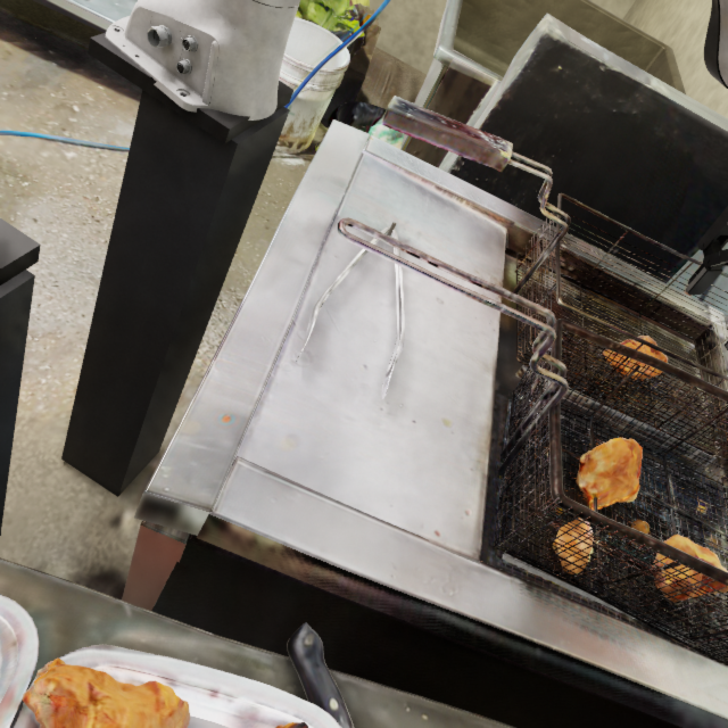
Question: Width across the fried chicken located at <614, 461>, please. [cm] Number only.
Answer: 7.1

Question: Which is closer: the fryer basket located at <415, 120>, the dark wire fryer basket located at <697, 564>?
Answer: dark wire fryer basket

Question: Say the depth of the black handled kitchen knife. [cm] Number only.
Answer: 50.6

